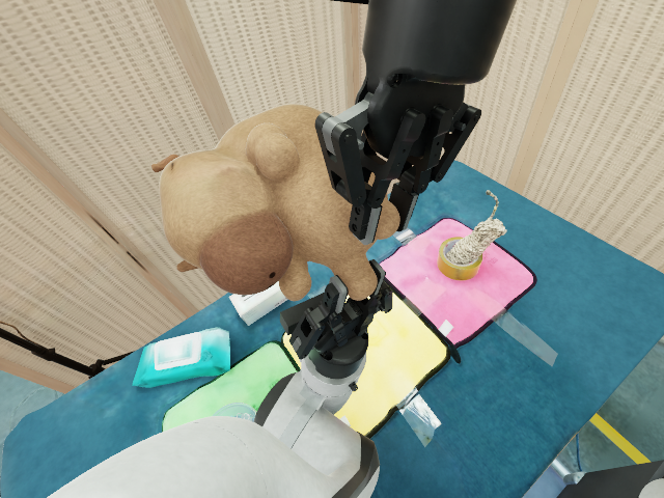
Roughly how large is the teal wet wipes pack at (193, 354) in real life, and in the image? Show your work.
Real size ≈ 21.2 cm
Edge pixels: (138, 365), (230, 348)
Size in pixels = √((230 − 138)² + (365 − 348)²) = 94 px
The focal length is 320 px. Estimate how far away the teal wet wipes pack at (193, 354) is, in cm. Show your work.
Depth = focal length × real size ÷ size in pixels = 320 × 21.2 ÷ 94 = 72.2 cm
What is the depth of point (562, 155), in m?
1.245
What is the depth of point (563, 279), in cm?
77.5
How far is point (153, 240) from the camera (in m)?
1.216
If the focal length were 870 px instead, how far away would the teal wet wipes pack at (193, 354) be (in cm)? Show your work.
Depth = focal length × real size ÷ size in pixels = 870 × 21.2 ÷ 94 = 196.2 cm
